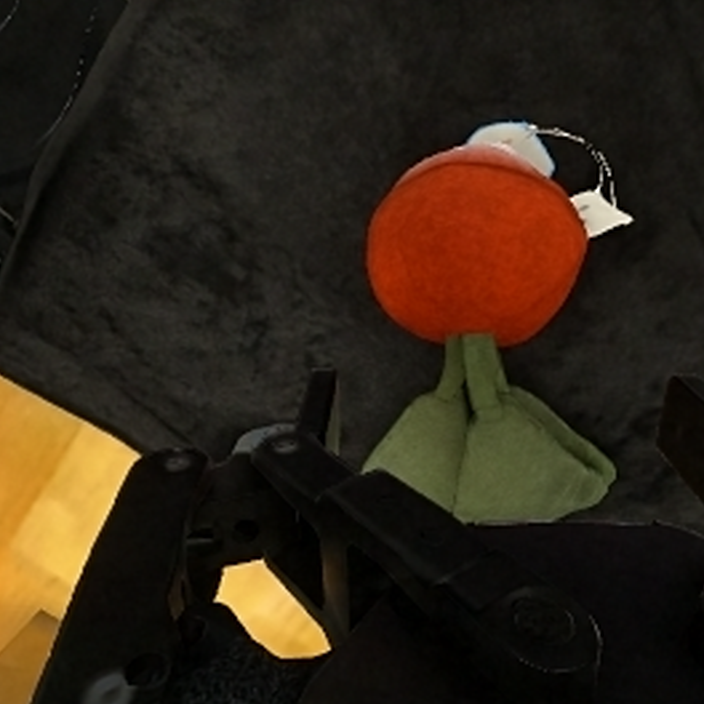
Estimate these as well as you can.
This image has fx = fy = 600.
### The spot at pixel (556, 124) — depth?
24.9 centimeters

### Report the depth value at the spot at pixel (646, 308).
26.5 centimeters

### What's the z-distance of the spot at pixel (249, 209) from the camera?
29.0 centimeters

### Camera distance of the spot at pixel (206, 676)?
7.3 centimeters

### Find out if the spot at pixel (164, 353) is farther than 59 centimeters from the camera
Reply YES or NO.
NO

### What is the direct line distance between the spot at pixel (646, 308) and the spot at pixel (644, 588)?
21.1 centimeters

